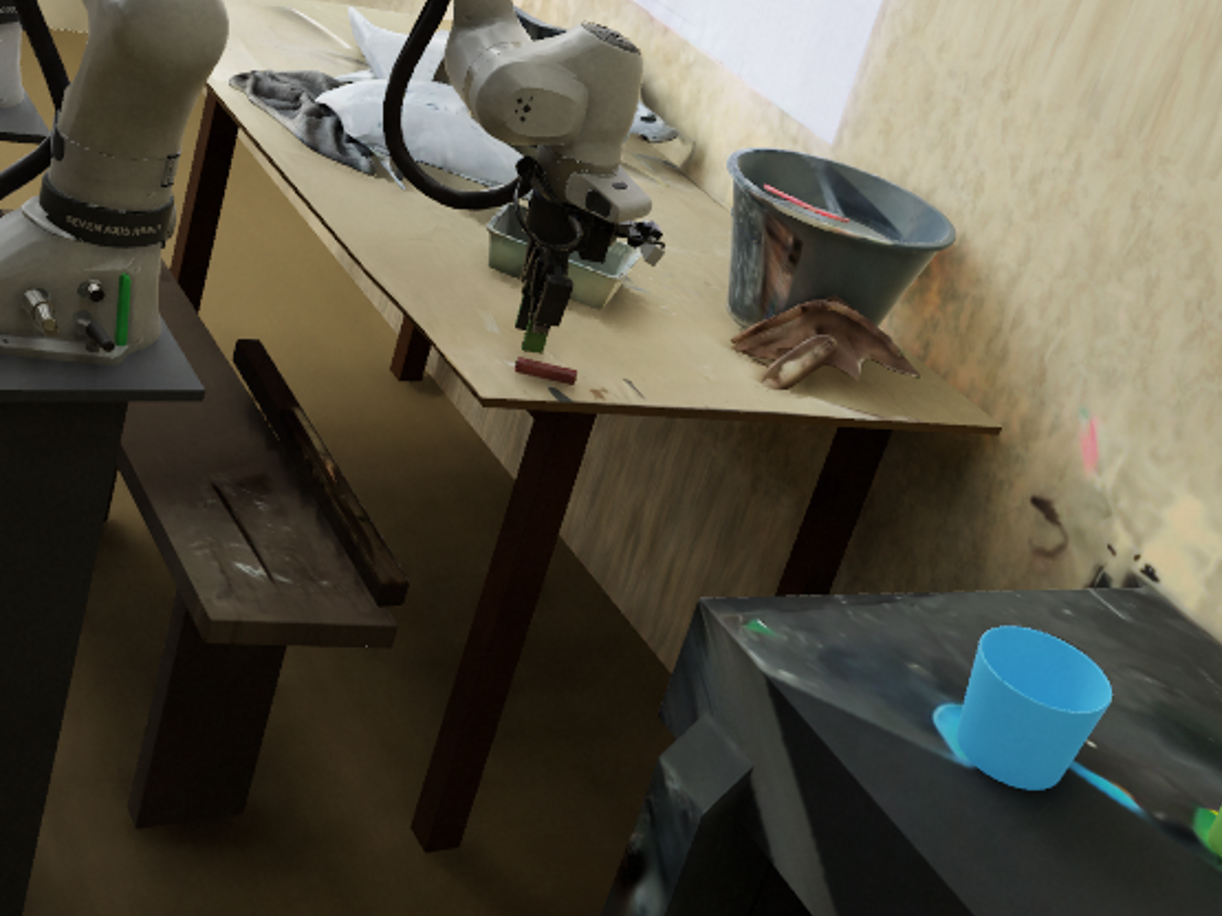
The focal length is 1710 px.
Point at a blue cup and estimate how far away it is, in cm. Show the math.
Location: (1020, 747)
Endpoints: (979, 769), (1065, 640)
Apparent size = √((1065 − 979)² + (769 − 640)²) = 155 px
Real size ≈ 14.7 cm
Depth = focal length × real size / apparent size = 1710 × 14.7 / 155 = 162.2 cm
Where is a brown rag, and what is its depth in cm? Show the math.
Location: (839, 329)
Endpoints: (733, 349), (886, 335)
Apparent size = √((886 − 733)² + (349 − 335)²) = 154 px
Real size ≈ 18.8 cm
Depth = focal length × real size / apparent size = 1710 × 18.8 / 154 = 208.8 cm
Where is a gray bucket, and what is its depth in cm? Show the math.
Location: (846, 236)
Endpoints: (730, 238), (955, 238)
Apparent size = 955 − 730 = 225 px
Real size ≈ 27.8 cm
Depth = focal length × real size / apparent size = 1710 × 27.8 / 225 = 211.3 cm
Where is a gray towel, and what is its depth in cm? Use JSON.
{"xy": [276, 97], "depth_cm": 238.7}
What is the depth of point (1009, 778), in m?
1.494
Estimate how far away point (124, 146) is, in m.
1.535
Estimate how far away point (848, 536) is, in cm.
229.3
